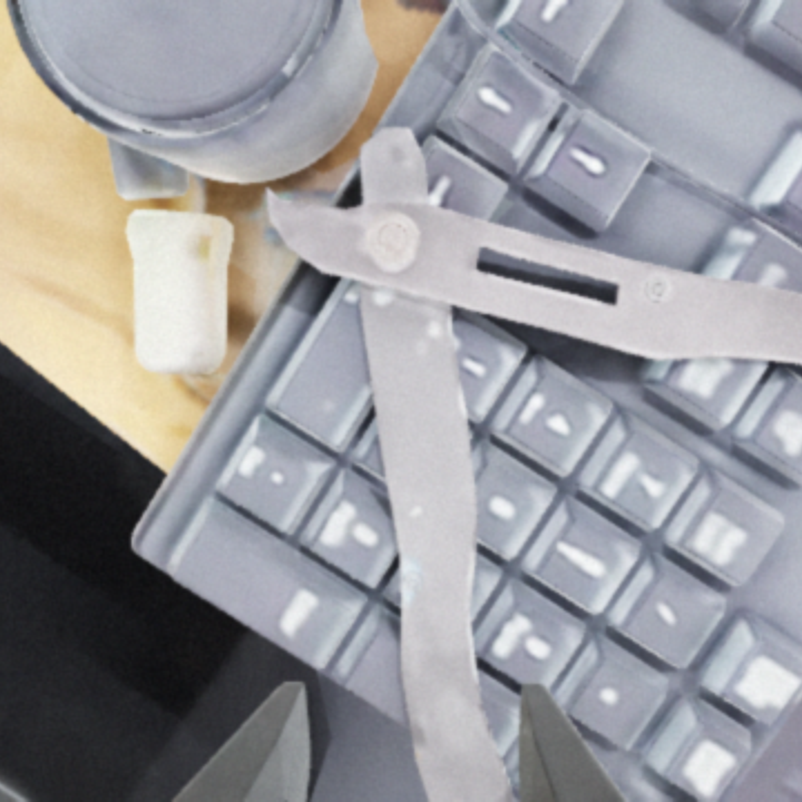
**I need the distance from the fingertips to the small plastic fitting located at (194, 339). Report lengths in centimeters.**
8.5 centimeters

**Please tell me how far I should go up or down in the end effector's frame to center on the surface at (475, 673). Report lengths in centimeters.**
2.2 centimeters down

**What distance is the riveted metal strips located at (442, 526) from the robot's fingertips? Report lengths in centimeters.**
4.2 centimeters

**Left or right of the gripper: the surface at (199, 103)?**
left

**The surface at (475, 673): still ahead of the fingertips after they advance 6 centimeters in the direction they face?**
no

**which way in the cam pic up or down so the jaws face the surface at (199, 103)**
up

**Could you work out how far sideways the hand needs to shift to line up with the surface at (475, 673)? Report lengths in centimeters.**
1.0 centimeters to the right

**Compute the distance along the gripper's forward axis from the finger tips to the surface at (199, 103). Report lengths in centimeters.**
4.8 centimeters

